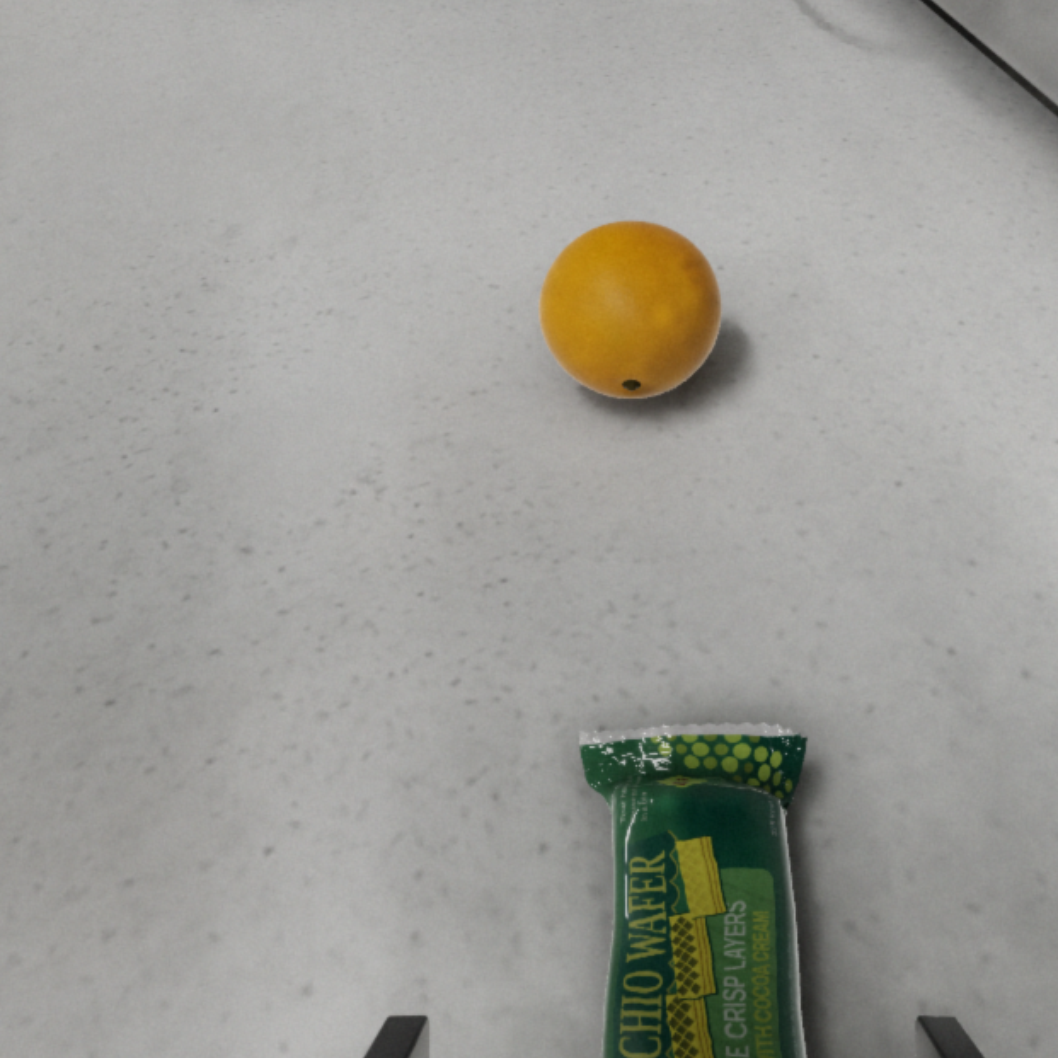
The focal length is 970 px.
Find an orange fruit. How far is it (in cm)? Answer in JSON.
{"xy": [643, 293], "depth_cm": 29.8}
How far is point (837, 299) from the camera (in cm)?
37.1
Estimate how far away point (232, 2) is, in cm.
55.7
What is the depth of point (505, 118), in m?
0.465
